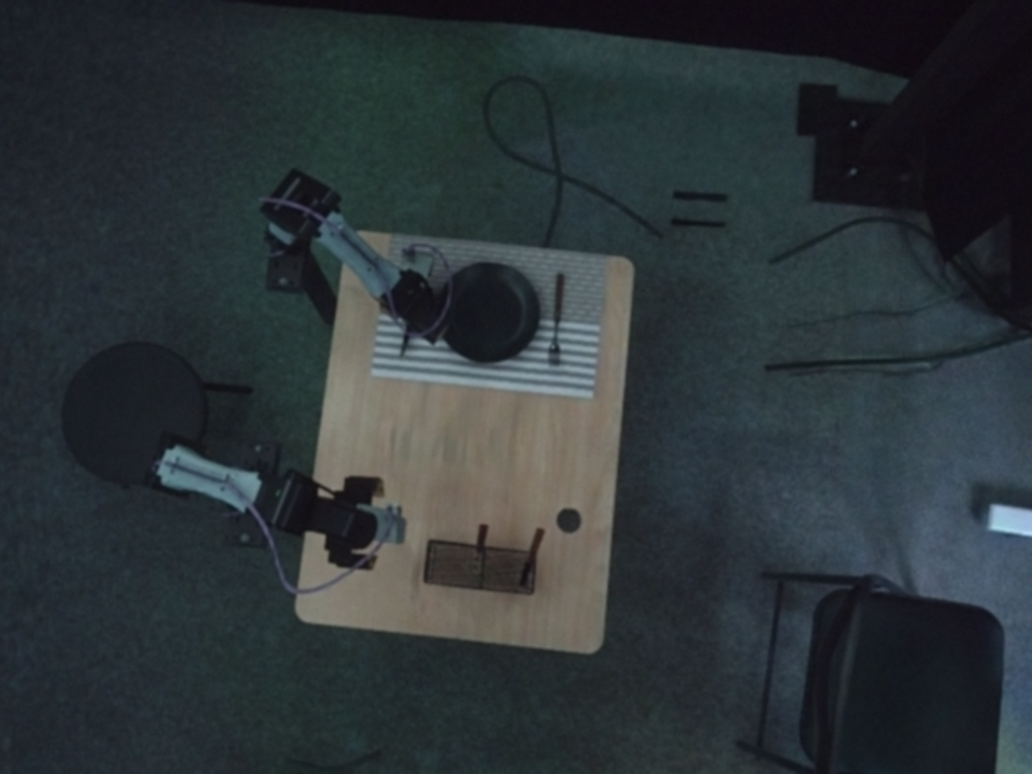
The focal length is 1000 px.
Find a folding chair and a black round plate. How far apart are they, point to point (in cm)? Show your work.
Folding chair: pixel (895, 695), depth ≈ 204.9 cm
Black round plate: pixel (497, 316), depth ≈ 202.7 cm
Offset across the image ≈ 112.8 cm
Depth offset = 204.9 − 202.7 = 2.2 cm
Total distance = √(offset across the image² + depth offset²) = √(112.8² + 2.2²) = 112.8 cm
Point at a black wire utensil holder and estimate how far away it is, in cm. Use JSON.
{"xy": [534, 574], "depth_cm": 181.6}
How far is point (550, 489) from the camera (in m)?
1.973
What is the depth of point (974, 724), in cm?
203.5
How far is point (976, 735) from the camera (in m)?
2.032
